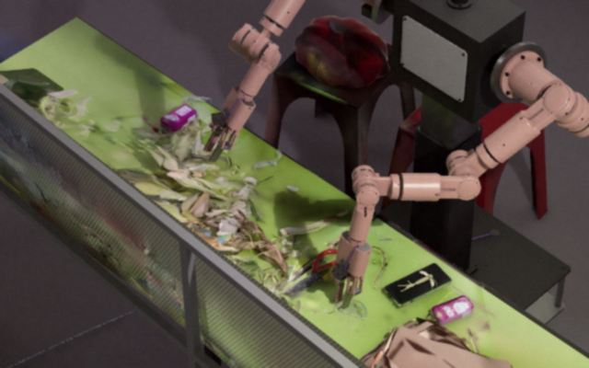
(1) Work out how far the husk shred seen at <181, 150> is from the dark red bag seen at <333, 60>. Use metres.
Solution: 0.88 m
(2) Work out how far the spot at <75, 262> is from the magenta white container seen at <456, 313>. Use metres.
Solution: 1.72 m
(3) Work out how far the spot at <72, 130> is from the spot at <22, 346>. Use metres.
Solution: 0.87 m
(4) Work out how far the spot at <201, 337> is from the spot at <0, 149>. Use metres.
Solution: 0.79 m
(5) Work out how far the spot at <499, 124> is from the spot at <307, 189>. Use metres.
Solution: 0.97 m
